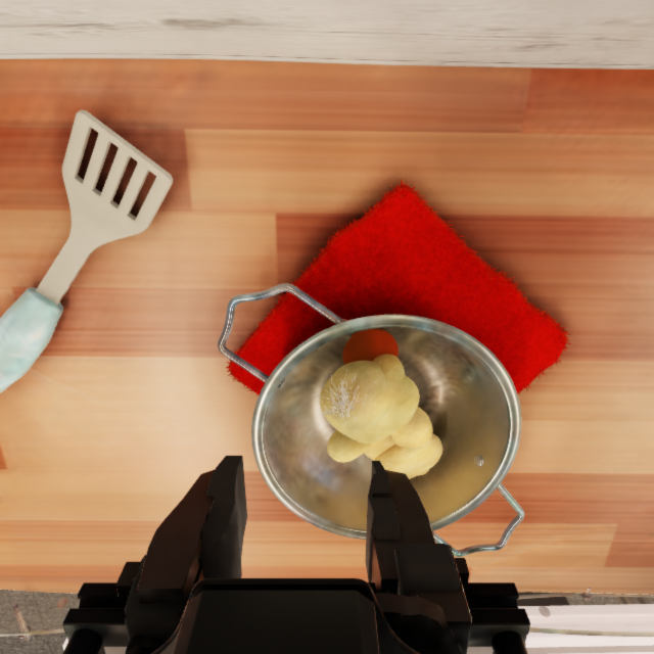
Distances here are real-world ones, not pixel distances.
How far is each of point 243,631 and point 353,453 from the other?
0.375 feet

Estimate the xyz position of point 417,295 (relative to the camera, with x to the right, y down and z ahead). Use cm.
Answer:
(3.4, -1.2, 18.7)

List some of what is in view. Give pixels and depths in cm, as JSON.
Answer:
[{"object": "spatula", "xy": [35, 319], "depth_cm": 18.7}]

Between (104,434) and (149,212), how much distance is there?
0.106 meters

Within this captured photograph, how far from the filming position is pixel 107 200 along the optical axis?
0.173 m

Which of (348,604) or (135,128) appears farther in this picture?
(135,128)

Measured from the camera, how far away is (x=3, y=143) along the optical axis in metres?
0.171

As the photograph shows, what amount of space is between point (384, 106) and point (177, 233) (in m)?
0.086

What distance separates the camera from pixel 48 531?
0.791 ft

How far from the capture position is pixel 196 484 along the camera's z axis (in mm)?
132

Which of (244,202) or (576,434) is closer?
(244,202)

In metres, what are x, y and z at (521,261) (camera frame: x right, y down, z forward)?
(0.074, -0.025, 0.189)

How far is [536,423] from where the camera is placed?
21.8 centimetres

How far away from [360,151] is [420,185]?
0.081ft

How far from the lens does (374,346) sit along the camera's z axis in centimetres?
17.9

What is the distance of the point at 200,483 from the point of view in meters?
0.132

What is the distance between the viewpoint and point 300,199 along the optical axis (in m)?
0.179

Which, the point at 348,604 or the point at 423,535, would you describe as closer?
the point at 348,604
